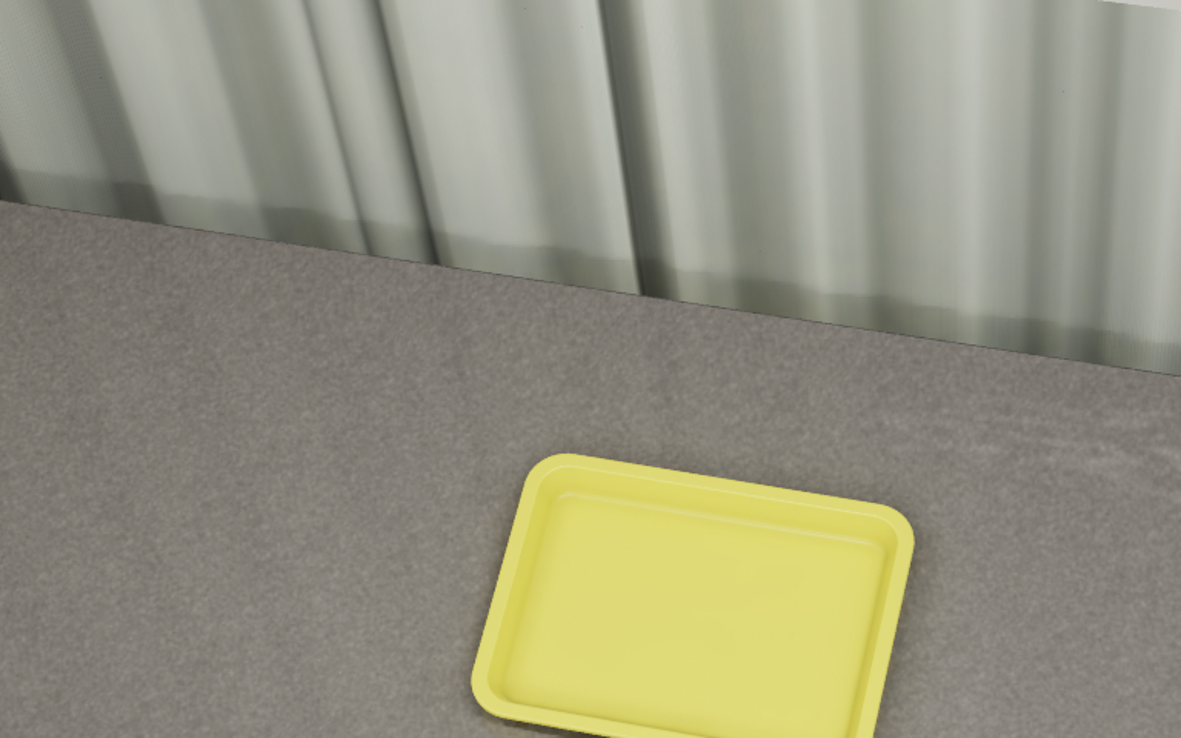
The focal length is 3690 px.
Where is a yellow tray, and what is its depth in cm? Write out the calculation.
Position in the image: (806, 629)
Edges: (498, 580), (893, 645)
Apparent span = sqrt((893 - 498)**2 + (645 - 580)**2) = 400 px
True span ~ 39.9 cm
Distance from the camera = focal length * true span / apparent span = 3690 * 39.9 / 400 = 368.1 cm
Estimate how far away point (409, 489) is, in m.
3.789
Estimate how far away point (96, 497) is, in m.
3.817
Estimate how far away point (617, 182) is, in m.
3.844
